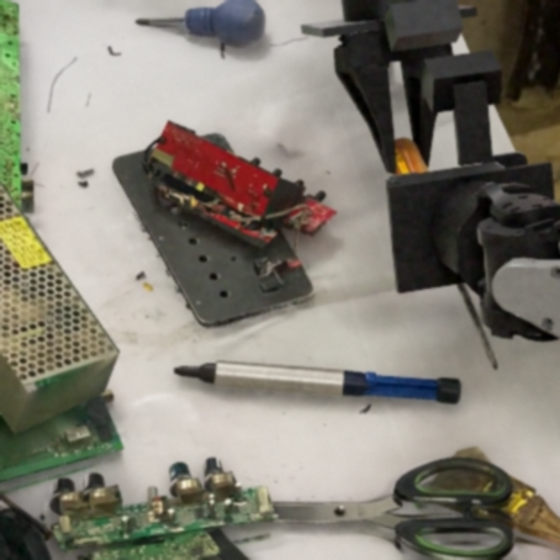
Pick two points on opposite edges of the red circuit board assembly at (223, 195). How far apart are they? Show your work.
Real span ≈ 5.1 cm
Endpoints: (210, 222), (243, 158)
Span in the image = √((243 - 210)² + (222 - 158)²) = 72 px
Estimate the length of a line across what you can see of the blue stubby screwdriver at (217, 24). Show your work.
Real span ≈ 9.6 cm
Endpoints: (137, 24), (265, 24)
Span in the image = 265 - 137 = 128 px
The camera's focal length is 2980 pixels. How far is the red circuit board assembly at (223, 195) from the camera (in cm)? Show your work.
Depth = focal length · real span / span in the image = 2980 · 5.1 / 72 = 211.1 cm
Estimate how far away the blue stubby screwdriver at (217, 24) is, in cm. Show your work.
Depth = focal length · real span / span in the image = 2980 · 9.6 / 128 = 223.5 cm
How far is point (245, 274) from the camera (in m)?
2.012
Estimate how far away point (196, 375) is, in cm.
194.2
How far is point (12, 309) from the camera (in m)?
1.869
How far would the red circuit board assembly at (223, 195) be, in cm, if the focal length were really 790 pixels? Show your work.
Depth = focal length · real span / span in the image = 790 · 5.1 / 72 = 56.0 cm
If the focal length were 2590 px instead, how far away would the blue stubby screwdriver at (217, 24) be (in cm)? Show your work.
Depth = focal length · real span / span in the image = 2590 · 9.6 / 128 = 194.2 cm
